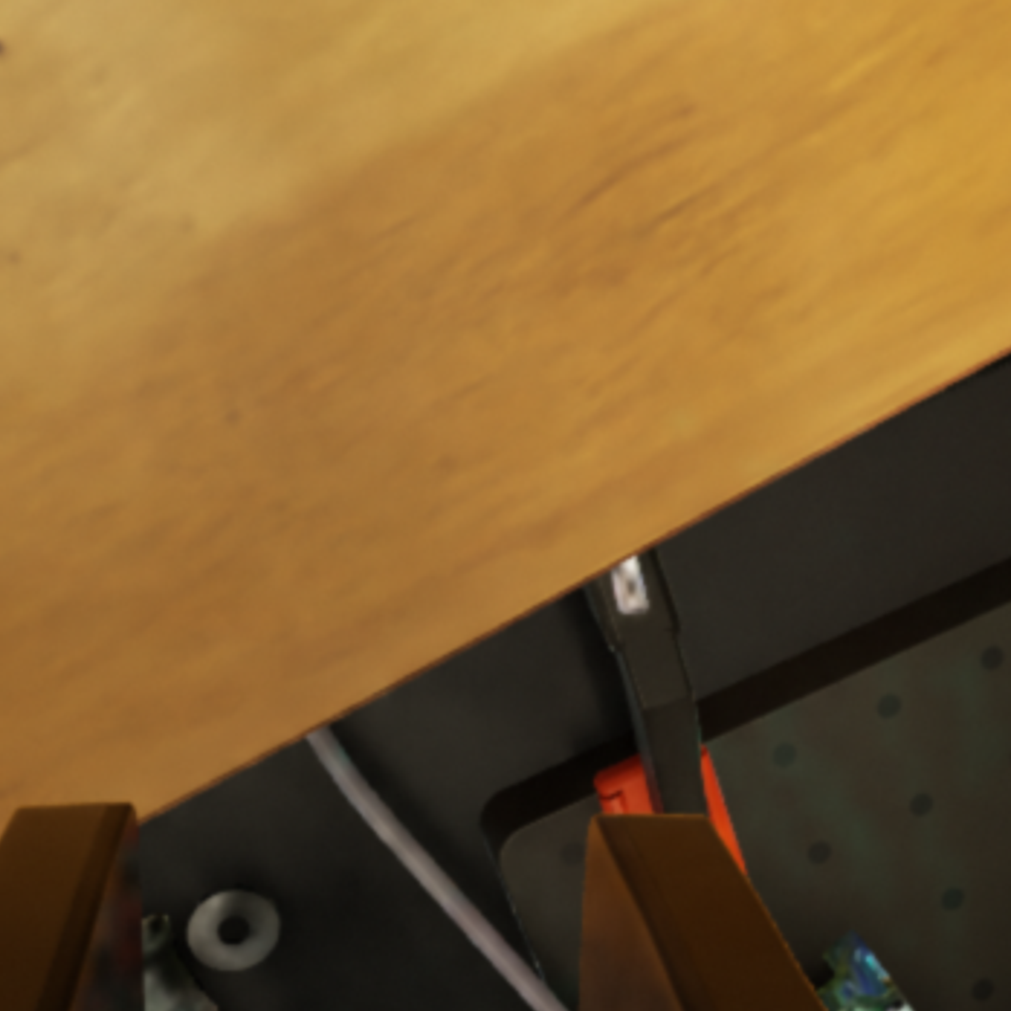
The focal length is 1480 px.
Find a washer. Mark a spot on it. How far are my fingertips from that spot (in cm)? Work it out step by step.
Where the fingertips would meet: at (365, 958), depth ≈ 9.1 cm
Washer: at (198, 925), depth ≈ 31.6 cm
Forward = object depth - fingertip depth = 31.6 - 9.1 = 22.5 cm
Right of the fingertips ≈ -3.2 cm
Down from the fingertips ≈ 6.3 cm
Distance = sqrt(forward^2 + right^2 + down^2) = sqrt(22.5^2 + (-3.2)^2 + 6.3^2) = 23.6 cm
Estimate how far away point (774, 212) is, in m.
0.201
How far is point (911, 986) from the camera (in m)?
0.337
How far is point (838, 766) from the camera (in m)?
0.322
